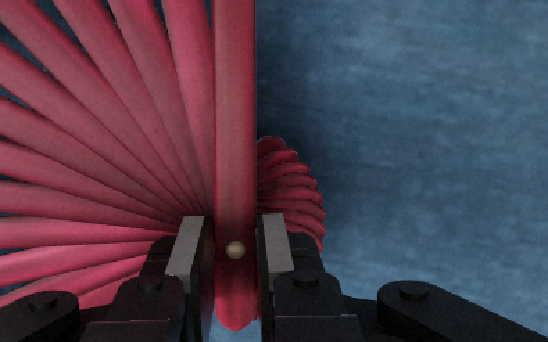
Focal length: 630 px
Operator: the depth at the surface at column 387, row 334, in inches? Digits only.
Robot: 4
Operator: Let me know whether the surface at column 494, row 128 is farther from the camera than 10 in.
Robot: no
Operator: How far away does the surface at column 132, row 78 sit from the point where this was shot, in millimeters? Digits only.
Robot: 151
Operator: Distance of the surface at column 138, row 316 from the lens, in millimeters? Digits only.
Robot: 103
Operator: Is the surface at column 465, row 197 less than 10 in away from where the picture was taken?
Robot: yes
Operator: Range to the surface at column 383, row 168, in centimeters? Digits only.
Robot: 18
